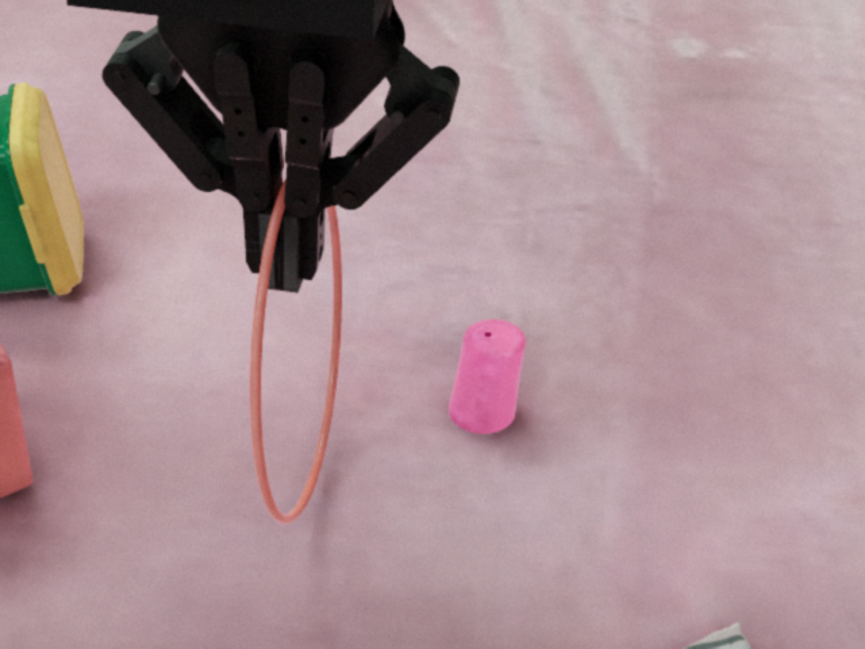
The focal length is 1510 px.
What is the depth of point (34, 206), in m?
0.705
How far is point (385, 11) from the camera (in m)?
0.503
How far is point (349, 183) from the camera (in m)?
0.541
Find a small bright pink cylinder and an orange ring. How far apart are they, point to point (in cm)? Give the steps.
Small bright pink cylinder: pixel (492, 375), depth ≈ 66.7 cm
Orange ring: pixel (333, 211), depth ≈ 64.5 cm
Gap across the image ≈ 9.9 cm
Depth gap = 66.7 - 64.5 = 2.2 cm
Total distance = sqrt(gap across the image^2 + depth gap^2) = sqrt(9.9^2 + 2.2^2) = 10.1 cm
